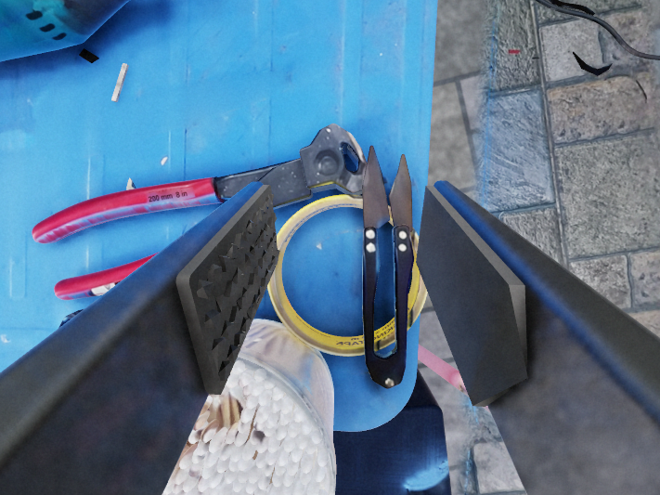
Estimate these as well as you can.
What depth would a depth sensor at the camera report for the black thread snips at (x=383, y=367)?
0.156 m.
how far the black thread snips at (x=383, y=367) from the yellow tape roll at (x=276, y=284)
0.071 m.
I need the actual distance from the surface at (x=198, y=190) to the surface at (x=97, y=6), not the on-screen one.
0.108 m.
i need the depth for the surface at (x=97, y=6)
0.156 m.
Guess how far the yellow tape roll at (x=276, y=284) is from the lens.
0.166 m.
